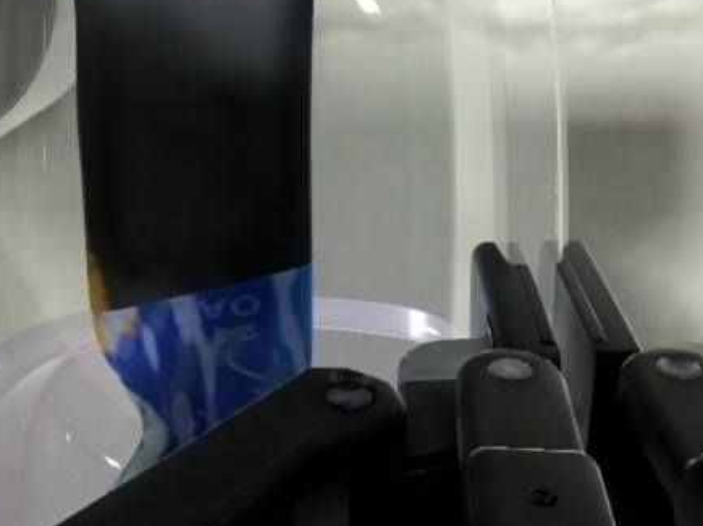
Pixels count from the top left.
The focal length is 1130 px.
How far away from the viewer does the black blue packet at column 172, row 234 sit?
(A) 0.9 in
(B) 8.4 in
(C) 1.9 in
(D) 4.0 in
B

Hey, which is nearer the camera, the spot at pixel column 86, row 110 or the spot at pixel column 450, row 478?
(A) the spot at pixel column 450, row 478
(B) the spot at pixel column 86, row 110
A

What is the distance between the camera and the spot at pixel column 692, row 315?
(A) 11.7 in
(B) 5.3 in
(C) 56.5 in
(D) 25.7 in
A

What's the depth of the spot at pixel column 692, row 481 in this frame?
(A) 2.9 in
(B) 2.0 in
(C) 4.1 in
C

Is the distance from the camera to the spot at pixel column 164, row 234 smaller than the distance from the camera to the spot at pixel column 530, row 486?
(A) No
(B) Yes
A

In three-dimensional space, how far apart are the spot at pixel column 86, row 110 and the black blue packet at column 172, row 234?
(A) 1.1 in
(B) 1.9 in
A

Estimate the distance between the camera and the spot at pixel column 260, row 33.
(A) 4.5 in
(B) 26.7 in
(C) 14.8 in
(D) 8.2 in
D

